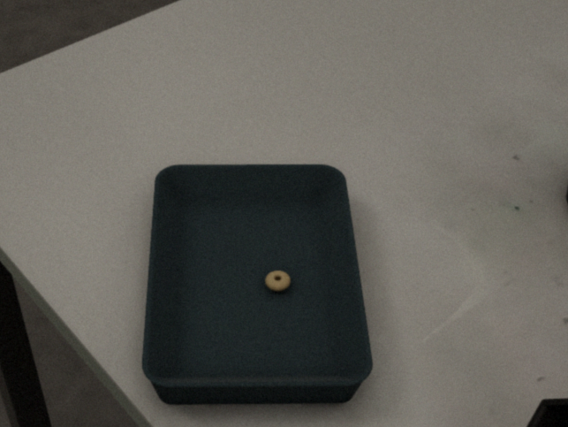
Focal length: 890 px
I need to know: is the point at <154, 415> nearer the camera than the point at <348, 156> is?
yep
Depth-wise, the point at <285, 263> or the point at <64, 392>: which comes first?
point at <285, 263>
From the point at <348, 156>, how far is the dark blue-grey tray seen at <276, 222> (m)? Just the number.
0.112
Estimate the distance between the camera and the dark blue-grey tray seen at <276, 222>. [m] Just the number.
0.701
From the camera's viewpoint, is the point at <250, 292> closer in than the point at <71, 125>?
yep
